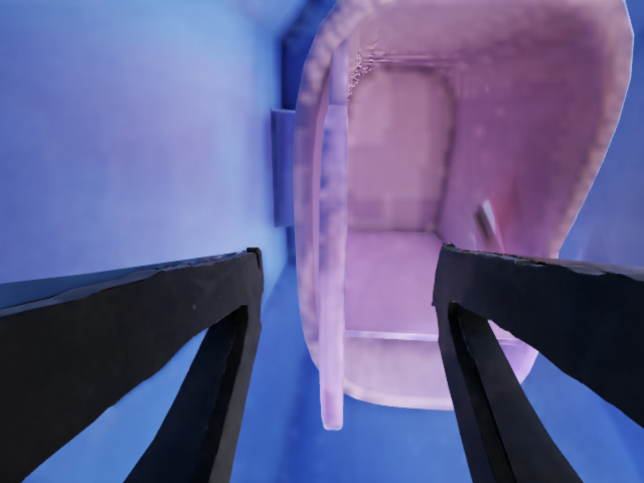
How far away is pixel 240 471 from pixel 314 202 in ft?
0.49

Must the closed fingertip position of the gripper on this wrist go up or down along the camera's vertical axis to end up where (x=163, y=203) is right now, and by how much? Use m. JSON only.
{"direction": "up", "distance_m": 0.021}

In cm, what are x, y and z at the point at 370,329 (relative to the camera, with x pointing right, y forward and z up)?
(2.8, 17.4, -4.9)

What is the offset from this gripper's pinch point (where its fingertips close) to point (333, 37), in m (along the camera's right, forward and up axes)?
(-0.002, 0.040, 0.080)

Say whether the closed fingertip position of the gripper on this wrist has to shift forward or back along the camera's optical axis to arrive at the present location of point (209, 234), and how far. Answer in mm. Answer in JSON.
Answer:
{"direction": "forward", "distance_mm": 88}

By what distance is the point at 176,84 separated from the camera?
0.396 feet

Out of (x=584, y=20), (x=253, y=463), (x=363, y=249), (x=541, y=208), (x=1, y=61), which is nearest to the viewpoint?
(x=1, y=61)

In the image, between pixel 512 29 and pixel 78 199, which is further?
pixel 512 29

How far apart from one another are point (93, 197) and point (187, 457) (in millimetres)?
74

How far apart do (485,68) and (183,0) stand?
6.40 inches

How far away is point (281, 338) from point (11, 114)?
0.22 meters

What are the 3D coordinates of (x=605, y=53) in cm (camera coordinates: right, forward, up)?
(10.5, 10.9, 6.9)

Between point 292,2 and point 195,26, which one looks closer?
point 195,26

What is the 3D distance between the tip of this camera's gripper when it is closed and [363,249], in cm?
19.5

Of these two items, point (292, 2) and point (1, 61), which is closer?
point (1, 61)

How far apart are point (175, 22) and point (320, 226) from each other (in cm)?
10.0

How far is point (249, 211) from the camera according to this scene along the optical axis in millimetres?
211

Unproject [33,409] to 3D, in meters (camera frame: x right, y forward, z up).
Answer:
(-0.018, 0.021, -0.011)

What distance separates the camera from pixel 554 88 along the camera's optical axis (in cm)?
13.8

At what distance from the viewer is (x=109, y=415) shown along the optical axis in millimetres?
107

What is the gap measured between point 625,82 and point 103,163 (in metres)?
0.18

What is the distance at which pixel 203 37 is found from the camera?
0.14 metres

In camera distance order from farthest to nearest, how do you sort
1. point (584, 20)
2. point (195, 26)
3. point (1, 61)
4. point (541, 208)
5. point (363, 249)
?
1. point (363, 249)
2. point (541, 208)
3. point (195, 26)
4. point (584, 20)
5. point (1, 61)

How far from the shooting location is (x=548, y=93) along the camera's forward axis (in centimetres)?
14.3

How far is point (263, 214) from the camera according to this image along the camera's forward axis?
9.49 inches

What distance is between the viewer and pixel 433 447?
205mm

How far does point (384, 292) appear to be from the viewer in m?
0.21
